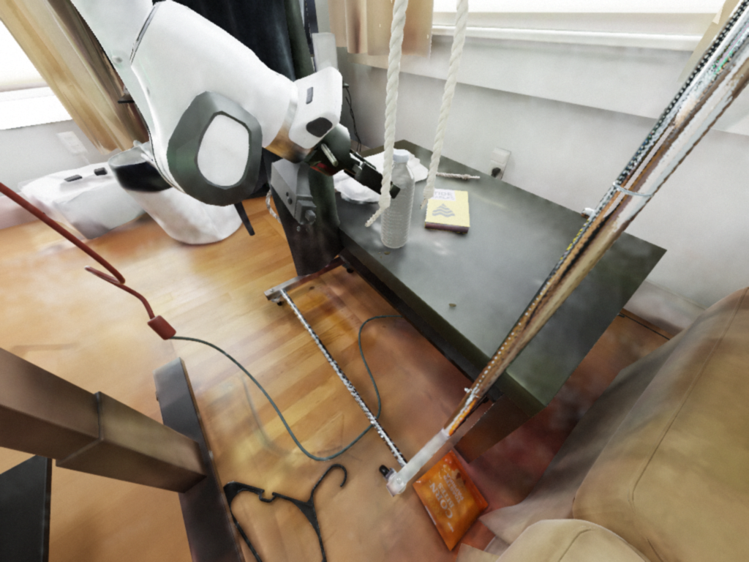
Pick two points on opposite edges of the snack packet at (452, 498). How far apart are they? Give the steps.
Real size: about 13.2 cm
Edges: (429, 514), (474, 484)
Size in pixels = sqrt((474 - 429)^2 + (514 - 484)^2) = 54 px
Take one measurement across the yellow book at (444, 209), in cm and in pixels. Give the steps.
Real size: about 10.6 cm
Edges: (427, 207), (468, 212)
Size in pixels = sqrt((468 - 427)^2 + (212 - 207)^2) = 41 px
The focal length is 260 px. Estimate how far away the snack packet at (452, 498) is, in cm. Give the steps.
Distance = focal length * real size / size in pixels = 260 * 13.2 / 54 = 63.6 cm
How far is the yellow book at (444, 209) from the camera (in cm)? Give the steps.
Distance = focal length * real size / size in pixels = 260 * 10.6 / 41 = 67.2 cm
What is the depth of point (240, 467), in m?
0.682
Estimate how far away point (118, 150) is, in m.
1.533
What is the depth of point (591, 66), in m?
0.797
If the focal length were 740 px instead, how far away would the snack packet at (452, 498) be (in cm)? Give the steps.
Distance = focal length * real size / size in pixels = 740 * 13.2 / 54 = 180.9 cm
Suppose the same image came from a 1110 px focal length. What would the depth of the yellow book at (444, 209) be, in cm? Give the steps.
Distance = focal length * real size / size in pixels = 1110 * 10.6 / 41 = 287.0 cm
